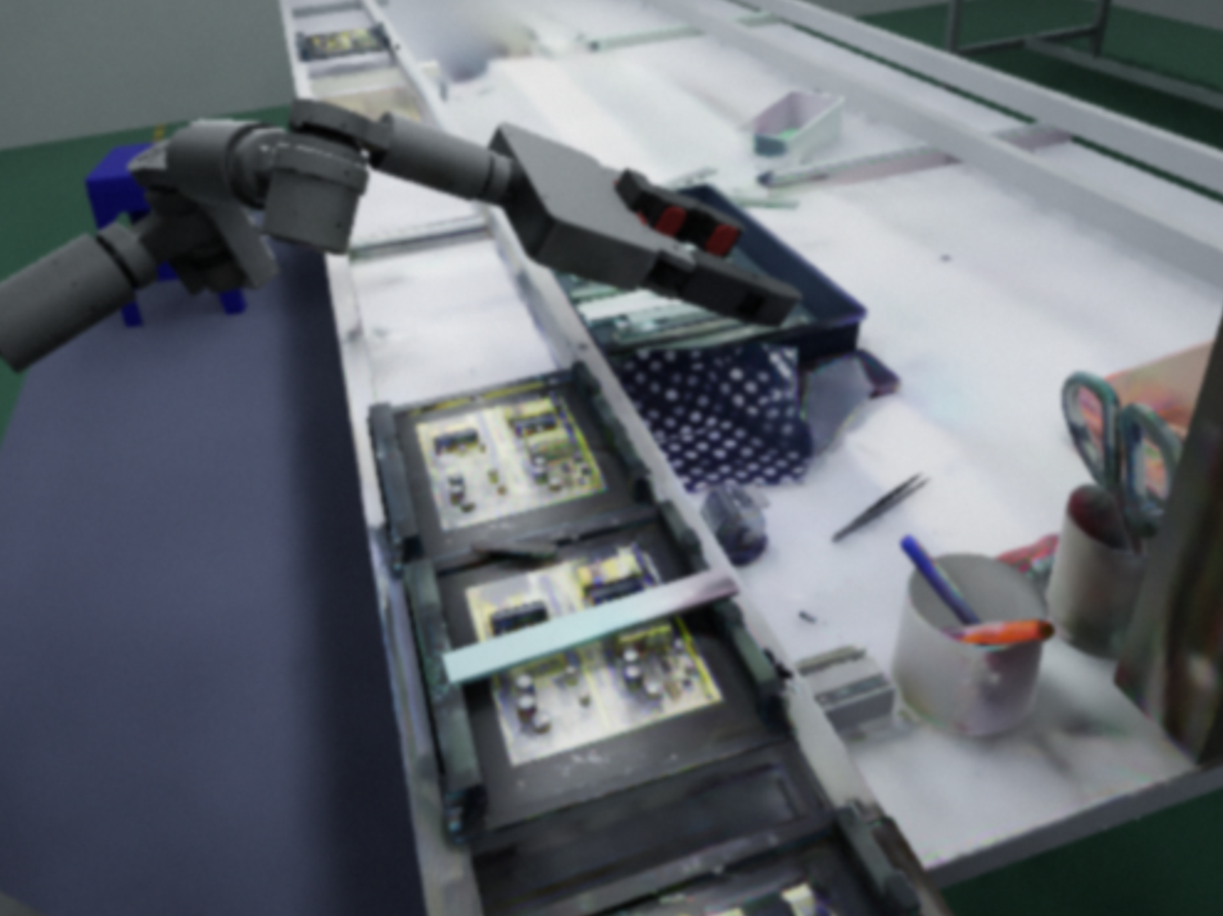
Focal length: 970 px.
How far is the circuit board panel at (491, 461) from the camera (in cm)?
78.8
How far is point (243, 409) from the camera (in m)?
2.44
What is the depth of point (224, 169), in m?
0.78
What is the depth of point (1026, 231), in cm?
124.8
